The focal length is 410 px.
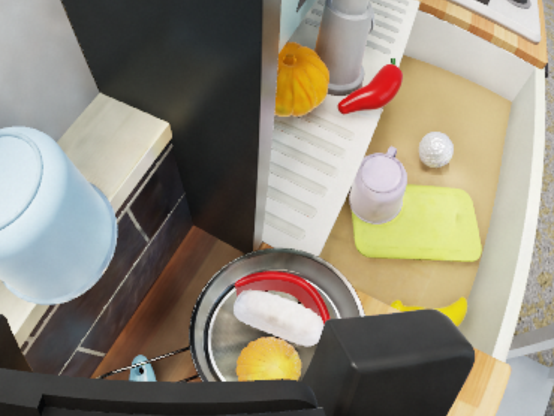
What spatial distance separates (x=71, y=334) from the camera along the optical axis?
16.7 centimetres

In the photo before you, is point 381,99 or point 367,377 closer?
point 367,377

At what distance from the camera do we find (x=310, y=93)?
0.277 meters

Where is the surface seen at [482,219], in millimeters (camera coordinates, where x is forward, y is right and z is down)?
(378, 208, 14)

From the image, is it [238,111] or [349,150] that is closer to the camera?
[238,111]

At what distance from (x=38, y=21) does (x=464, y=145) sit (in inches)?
16.40

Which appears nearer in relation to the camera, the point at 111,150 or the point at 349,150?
the point at 111,150

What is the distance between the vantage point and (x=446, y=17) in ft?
1.279

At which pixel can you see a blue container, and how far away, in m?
(42, 208), 0.095 m

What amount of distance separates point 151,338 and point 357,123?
8.44 inches

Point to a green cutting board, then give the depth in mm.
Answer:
[411,234], 363 mm

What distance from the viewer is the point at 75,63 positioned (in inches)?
5.64

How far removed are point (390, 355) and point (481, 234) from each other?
1.228 feet

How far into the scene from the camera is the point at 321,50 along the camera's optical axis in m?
0.295

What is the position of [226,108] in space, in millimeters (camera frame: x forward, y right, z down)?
(136, -17, -34)

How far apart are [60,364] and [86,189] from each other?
0.354 ft

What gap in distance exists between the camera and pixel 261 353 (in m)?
0.202

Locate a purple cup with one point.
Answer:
(378, 178)

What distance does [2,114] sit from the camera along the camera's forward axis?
0.389ft

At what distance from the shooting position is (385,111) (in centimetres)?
43.5
